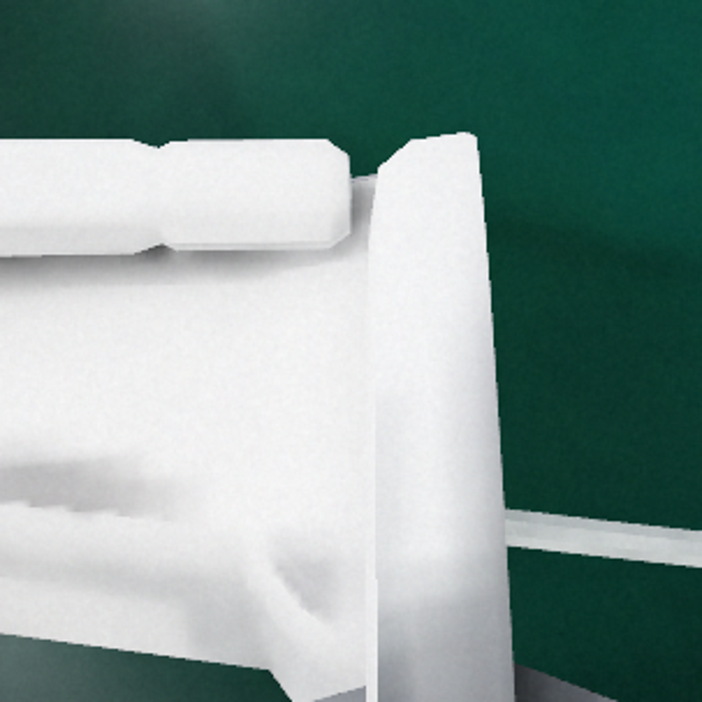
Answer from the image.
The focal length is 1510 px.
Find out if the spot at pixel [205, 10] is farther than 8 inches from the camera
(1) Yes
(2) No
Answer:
(1) Yes
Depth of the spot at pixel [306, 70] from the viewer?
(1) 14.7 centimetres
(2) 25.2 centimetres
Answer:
(2) 25.2 centimetres
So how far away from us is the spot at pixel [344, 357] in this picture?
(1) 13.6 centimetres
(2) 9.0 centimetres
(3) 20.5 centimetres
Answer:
(1) 13.6 centimetres
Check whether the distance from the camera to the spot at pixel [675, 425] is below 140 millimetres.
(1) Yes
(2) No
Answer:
(2) No
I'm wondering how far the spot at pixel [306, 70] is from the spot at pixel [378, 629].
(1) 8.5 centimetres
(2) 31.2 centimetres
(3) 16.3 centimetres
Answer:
(3) 16.3 centimetres
